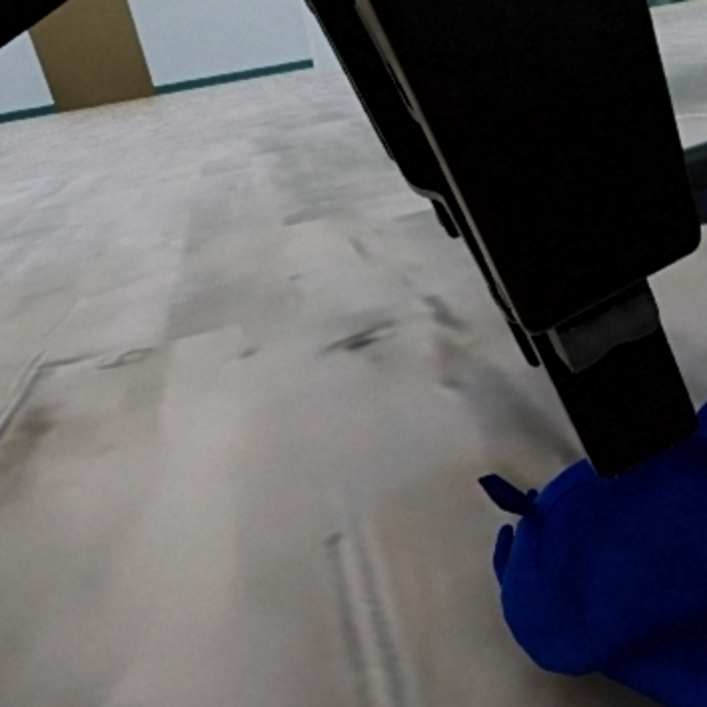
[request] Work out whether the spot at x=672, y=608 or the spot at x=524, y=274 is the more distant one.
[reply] the spot at x=672, y=608
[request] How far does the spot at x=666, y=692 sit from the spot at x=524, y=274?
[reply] around 153 mm
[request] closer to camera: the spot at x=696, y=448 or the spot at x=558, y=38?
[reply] the spot at x=558, y=38
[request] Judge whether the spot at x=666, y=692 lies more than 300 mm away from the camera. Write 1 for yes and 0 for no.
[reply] 0
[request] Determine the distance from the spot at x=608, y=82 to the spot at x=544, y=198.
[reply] around 14 mm
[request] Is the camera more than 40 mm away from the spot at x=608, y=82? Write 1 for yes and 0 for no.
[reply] 1
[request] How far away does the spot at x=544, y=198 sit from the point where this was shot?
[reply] around 89 mm
